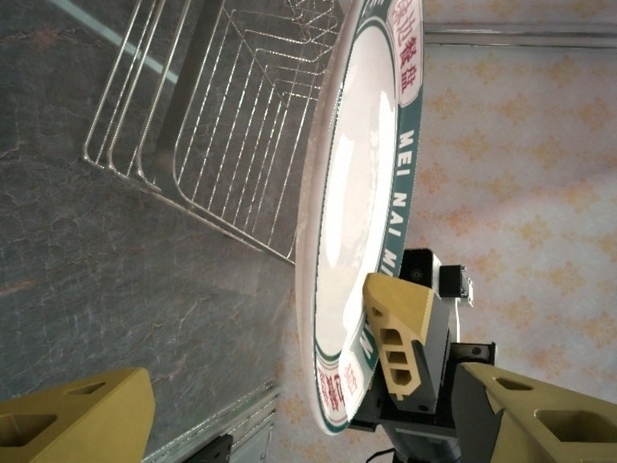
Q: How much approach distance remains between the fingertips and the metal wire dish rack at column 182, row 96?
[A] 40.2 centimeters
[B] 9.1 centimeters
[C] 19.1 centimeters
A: C
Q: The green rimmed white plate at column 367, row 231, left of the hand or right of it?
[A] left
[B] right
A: B
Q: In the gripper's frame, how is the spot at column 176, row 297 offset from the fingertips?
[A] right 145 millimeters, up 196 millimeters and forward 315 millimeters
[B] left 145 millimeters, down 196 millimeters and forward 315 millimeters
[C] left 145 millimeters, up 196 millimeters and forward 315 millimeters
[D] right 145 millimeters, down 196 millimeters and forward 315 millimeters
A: B
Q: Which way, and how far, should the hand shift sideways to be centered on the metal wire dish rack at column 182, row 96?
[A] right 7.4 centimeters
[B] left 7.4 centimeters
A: B
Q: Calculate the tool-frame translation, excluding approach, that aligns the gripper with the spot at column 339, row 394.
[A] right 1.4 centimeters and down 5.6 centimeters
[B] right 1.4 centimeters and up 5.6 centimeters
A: A
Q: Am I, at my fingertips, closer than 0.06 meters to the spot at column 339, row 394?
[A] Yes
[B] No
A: B
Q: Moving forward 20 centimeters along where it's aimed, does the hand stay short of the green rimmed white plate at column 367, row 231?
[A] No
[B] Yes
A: A
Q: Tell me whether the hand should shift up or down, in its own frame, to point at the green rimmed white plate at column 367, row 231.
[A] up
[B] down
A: B
